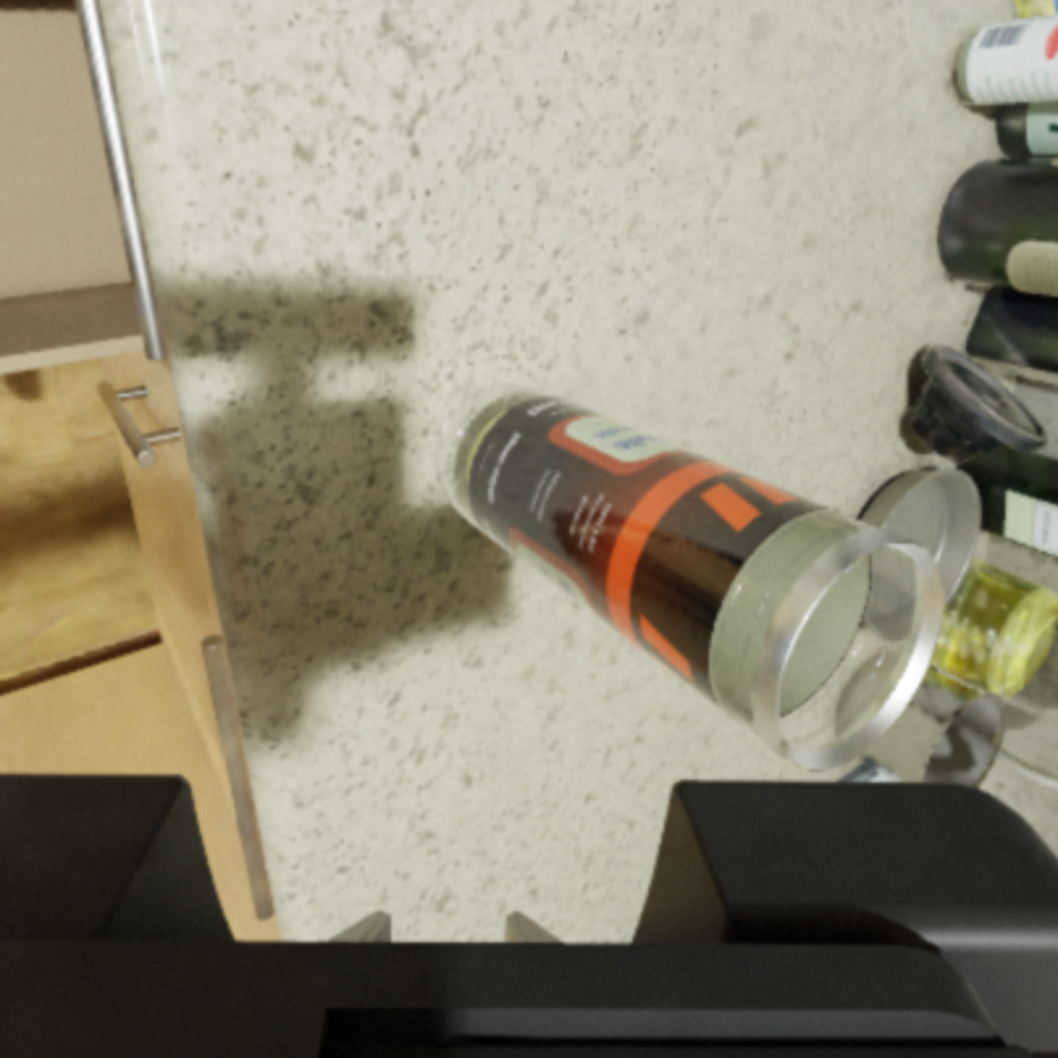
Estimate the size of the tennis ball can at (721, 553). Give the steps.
Actual size ~ 20.5 cm
Edge pixels: (495, 383), (913, 697)
Size in the image = sqrt((913 - 495)**2 + (697 - 383)**2) = 523 px
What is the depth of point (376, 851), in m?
0.455
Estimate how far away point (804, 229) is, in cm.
49.2
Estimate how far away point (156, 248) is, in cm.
32.5
